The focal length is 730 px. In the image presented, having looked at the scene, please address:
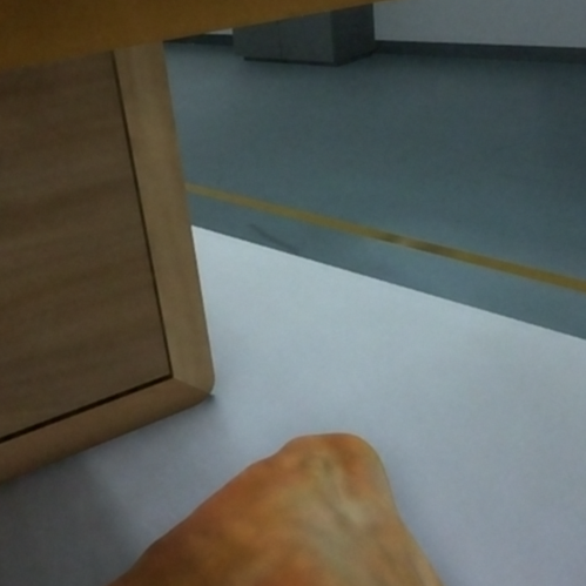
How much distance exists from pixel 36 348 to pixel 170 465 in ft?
0.190

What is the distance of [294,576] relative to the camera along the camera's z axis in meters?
0.151

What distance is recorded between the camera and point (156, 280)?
0.245 metres

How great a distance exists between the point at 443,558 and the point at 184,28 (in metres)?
0.174

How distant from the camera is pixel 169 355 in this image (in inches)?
10.18

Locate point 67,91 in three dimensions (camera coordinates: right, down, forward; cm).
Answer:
(-6.6, -5.9, 20.9)

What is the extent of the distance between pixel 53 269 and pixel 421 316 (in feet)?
0.510

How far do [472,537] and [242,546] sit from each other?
0.245ft

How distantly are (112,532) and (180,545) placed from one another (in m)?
0.059

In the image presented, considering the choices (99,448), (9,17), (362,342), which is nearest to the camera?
(9,17)

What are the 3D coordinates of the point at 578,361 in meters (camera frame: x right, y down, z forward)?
(0.107, 0.025, 0.272)

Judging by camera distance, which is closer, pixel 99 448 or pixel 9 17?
pixel 9 17

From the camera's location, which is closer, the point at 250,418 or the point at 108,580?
the point at 108,580

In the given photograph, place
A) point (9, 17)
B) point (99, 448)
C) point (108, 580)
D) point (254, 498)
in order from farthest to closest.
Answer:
1. point (99, 448)
2. point (108, 580)
3. point (254, 498)
4. point (9, 17)

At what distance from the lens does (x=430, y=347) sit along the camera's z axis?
0.290 m

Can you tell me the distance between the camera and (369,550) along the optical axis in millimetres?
167

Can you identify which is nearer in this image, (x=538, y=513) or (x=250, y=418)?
(x=538, y=513)

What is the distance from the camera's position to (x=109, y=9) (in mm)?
59

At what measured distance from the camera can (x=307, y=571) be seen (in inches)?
5.99

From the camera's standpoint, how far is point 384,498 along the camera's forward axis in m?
0.193

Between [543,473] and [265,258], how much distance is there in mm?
193

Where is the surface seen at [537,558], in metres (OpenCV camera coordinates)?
(0.065, 0.070, 0.197)

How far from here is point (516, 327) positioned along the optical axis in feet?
0.973
